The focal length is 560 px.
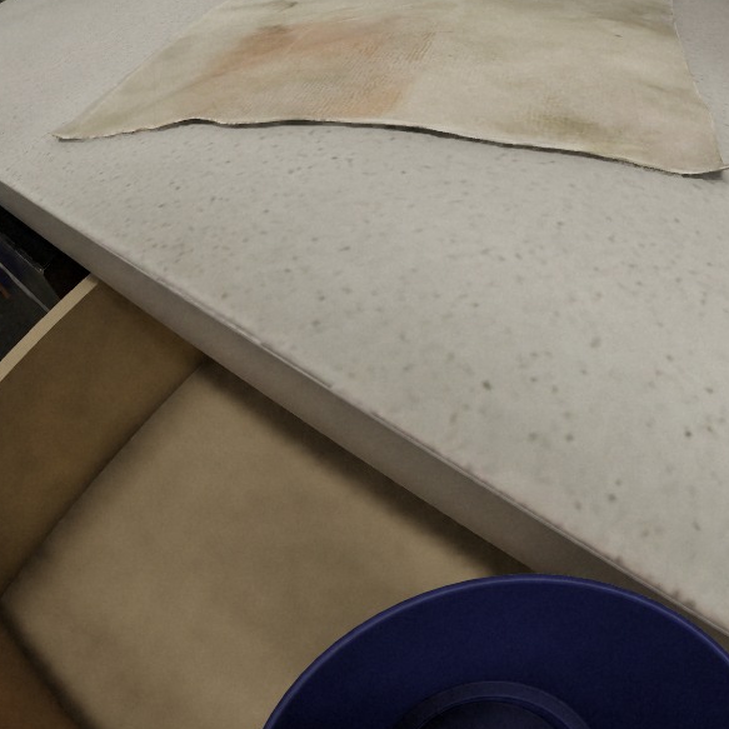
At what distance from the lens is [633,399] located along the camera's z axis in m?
0.116

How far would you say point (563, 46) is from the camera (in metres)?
0.231

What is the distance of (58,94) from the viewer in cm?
28.0

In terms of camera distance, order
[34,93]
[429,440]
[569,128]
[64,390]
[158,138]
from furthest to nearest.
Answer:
1. [34,93]
2. [64,390]
3. [158,138]
4. [569,128]
5. [429,440]

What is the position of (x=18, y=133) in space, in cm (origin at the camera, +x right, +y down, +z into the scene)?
(-19.6, -13.4, 25.6)

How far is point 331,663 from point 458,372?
0.243 feet

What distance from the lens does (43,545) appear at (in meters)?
0.284

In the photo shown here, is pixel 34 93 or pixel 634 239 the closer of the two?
pixel 634 239

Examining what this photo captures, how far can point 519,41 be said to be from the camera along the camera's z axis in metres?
0.236

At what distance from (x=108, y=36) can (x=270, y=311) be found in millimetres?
346

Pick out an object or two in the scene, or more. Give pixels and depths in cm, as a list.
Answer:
- stained cream cloth (617, 76): 21.0 cm

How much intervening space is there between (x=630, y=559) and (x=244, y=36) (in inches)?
12.14

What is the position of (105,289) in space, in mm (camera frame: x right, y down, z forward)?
(-130, -40, 260)

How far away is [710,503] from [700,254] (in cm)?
8.1

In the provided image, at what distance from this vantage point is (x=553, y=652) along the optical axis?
90 millimetres

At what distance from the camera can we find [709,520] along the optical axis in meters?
0.096

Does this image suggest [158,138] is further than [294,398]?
Yes

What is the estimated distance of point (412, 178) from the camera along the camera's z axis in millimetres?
171
